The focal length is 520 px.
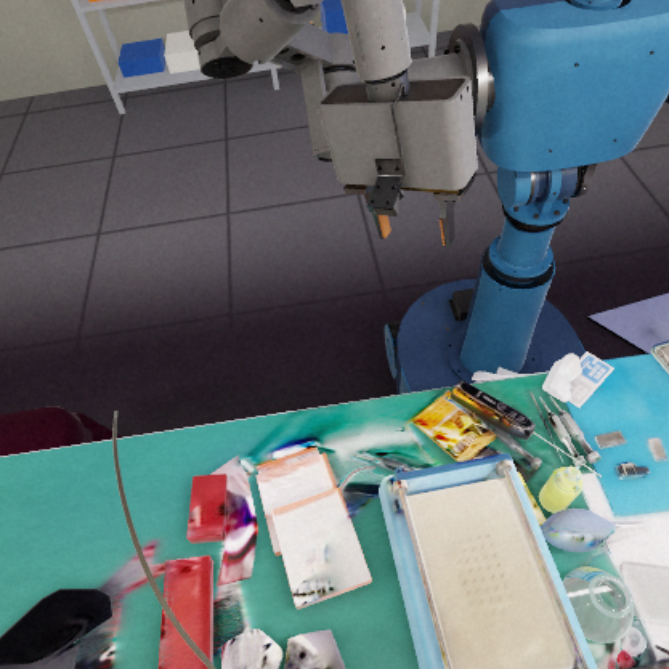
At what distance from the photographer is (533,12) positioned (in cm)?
74.3

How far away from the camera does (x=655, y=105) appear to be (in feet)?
2.71

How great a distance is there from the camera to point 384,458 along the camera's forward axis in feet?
2.43

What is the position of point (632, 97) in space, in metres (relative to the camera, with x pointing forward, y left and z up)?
(0.798, -0.449, 0.359)

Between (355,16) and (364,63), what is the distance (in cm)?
3.5

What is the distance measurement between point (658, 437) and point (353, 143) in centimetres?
58.9

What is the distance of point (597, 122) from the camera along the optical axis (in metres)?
0.82

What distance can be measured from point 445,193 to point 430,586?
15.68 inches

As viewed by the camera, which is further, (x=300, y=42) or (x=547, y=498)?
(x=300, y=42)

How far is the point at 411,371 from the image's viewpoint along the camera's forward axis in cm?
149.1

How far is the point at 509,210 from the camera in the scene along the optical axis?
1.05 meters

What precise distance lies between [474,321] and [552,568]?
821mm

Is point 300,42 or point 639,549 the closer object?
point 639,549

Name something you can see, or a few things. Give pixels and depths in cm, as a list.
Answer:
- heating machine (485, 597): 54.2 cm
- white wipe (571, 361): 80.0 cm
- black pouch (77, 605): 64.7 cm

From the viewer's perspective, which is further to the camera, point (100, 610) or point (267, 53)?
point (100, 610)

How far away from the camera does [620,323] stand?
1.85m

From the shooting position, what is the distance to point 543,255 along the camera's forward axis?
44.54 inches

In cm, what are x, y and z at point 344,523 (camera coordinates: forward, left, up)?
(67.0, -1.1, -24.0)
